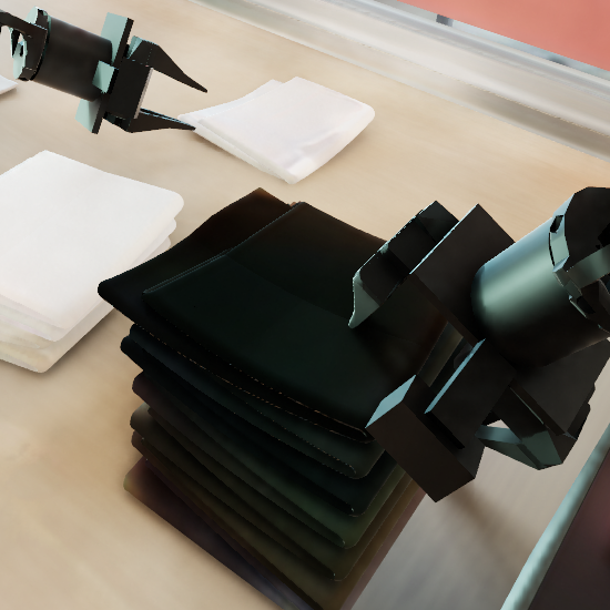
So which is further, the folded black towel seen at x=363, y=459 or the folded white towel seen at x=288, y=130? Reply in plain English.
Of the folded black towel seen at x=363, y=459 and the folded white towel seen at x=288, y=130, the more distant from the viewpoint is the folded white towel.
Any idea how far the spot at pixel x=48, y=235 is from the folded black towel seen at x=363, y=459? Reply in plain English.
A string stretched from the spot at pixel x=48, y=235 to the folded black towel seen at x=363, y=459 would measure 309mm.
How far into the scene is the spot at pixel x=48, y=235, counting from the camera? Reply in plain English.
The estimated depth of the spot at pixel x=48, y=235 from the camera is 523mm.
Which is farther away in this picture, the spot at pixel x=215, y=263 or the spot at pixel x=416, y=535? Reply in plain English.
Looking at the spot at pixel x=215, y=263 and the spot at pixel x=416, y=535, the one further back is the spot at pixel x=416, y=535.
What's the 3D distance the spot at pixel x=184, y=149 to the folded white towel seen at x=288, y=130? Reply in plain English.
Measured in 3D, the distance from the spot at pixel x=184, y=149 to the folded white towel seen at x=288, y=130 is 115mm.
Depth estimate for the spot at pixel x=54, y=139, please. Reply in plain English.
Judging by eye, the spot at pixel x=54, y=139 is 716mm from the camera.
